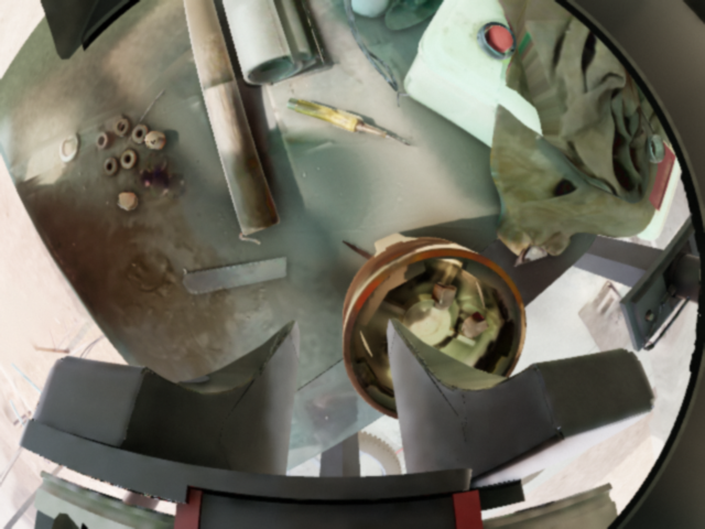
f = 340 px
### Please identify which of the brown wooden handle at (231,115) and the cap nut at (447,294) is closest to the gripper fingertips.
The cap nut.

### Would you need to slide right to line up with the grey blade at (228,276)?
Nope.

### How far forward until the jaws are level with the grey pipe at (245,23)?
23.2cm.

### tcp to the grey blade at (228,276) along the approach axis, how far
13.6cm.

### Sideways, where's the yellow screwdriver at (307,108) compared to the fingertips?
3.2cm left.

### Should the end effector go left or right so it's aligned with the grey pipe at (245,23)?
Left.

### how far ahead along the gripper direction is the yellow screwdriver at (307,108)
21.8cm.

